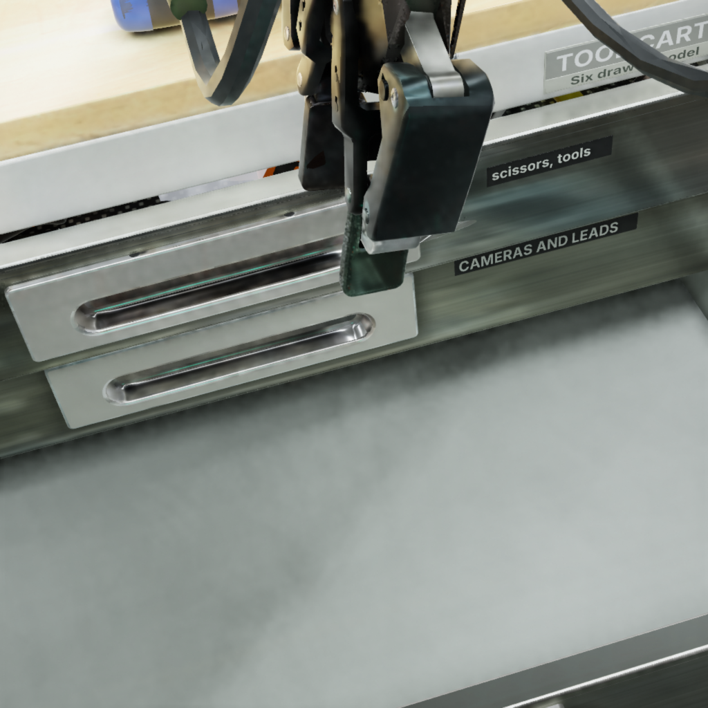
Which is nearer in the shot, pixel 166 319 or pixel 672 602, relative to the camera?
pixel 166 319

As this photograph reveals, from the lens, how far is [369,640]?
26.29 inches

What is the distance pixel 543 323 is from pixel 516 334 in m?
0.020

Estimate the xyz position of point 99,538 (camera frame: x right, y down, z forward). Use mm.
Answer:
(-149, 108, 728)

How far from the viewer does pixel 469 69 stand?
13.21 inches

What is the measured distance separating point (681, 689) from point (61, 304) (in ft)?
1.153

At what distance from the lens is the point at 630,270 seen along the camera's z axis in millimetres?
722

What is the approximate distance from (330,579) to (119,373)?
16.5 cm

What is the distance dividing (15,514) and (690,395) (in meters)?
0.416

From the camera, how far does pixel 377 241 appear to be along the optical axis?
0.372m

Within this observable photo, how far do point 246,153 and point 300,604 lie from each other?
0.256 m

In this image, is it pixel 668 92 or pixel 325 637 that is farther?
pixel 325 637

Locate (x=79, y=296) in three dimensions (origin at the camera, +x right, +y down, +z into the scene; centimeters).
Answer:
(-13.0, -2.7, 58.7)

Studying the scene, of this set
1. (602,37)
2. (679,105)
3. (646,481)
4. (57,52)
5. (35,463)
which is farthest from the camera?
(35,463)

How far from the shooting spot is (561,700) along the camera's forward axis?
1.883 feet

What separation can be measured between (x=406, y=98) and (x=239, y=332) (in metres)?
0.350

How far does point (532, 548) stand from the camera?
69.7cm

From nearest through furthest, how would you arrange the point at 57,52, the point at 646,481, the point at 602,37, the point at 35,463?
the point at 602,37
the point at 57,52
the point at 646,481
the point at 35,463

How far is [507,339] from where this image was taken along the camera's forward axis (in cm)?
80.3

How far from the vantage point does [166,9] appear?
557 mm

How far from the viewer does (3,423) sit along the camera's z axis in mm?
670

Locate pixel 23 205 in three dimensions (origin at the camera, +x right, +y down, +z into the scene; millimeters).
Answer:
(-152, -68, 569)
